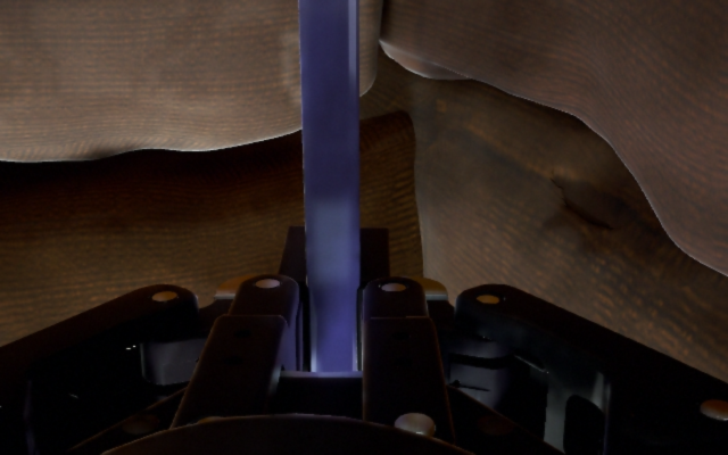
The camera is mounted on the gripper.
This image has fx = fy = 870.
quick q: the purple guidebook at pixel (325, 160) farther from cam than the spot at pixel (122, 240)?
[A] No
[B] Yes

A

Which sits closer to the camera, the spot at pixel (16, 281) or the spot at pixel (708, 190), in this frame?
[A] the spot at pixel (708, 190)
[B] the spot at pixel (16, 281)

A

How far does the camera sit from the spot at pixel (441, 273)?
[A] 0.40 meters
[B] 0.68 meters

A

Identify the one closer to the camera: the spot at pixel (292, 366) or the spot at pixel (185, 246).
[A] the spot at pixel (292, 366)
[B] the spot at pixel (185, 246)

A

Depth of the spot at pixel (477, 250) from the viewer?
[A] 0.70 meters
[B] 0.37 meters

B

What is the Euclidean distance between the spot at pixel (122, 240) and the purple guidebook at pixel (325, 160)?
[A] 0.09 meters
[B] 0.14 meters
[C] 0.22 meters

C

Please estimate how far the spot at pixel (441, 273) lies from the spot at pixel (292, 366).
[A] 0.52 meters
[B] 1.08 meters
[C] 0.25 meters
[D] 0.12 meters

C

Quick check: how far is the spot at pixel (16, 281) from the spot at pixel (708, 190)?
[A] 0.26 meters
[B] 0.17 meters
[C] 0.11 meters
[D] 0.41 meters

A

